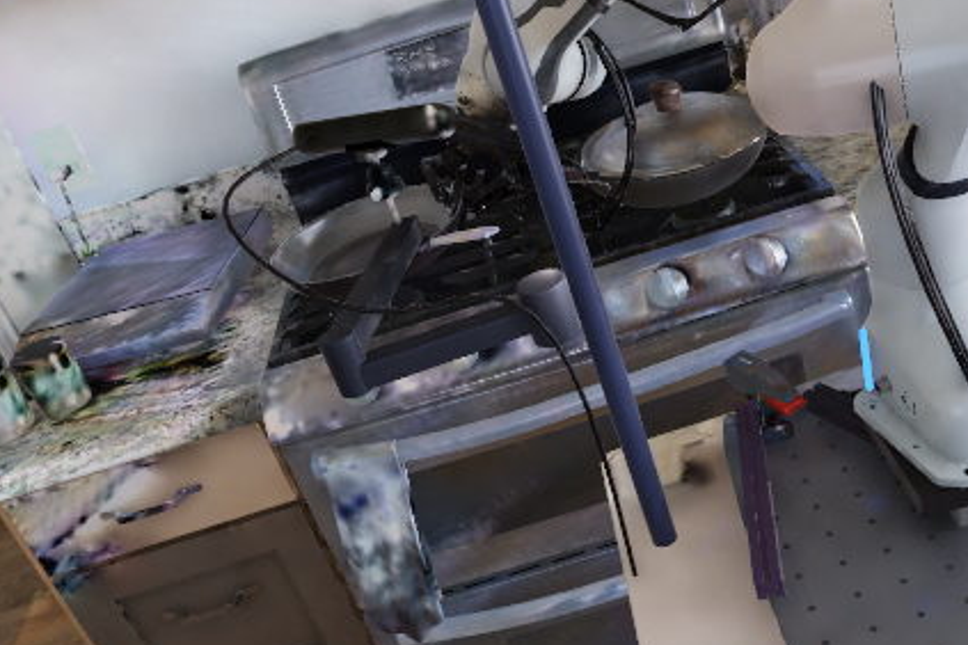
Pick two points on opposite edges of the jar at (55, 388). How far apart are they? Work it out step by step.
Real size: about 10.2 cm
Opposite edges: (32, 343), (68, 413)
Apparent size = sqrt((68 - 32)^2 + (413 - 343)^2) = 79 px
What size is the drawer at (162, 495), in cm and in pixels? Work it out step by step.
Real size: about 33.6 cm
Opposite edges: (22, 539), (281, 459)
Apparent size = sqrt((281 - 22)^2 + (539 - 459)^2) = 271 px
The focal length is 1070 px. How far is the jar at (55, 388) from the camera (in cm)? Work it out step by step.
Depth = focal length * real size / apparent size = 1070 * 10.2 / 79 = 138.2 cm
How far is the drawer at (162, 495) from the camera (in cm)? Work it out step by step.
Depth = focal length * real size / apparent size = 1070 * 33.6 / 271 = 132.7 cm
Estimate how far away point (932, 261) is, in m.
0.924
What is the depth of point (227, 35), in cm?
176.4
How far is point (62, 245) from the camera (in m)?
1.849
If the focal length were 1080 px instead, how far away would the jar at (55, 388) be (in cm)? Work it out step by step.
Depth = focal length * real size / apparent size = 1080 * 10.2 / 79 = 139.4 cm
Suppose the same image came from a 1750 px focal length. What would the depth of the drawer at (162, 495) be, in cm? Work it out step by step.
Depth = focal length * real size / apparent size = 1750 * 33.6 / 271 = 217.0 cm
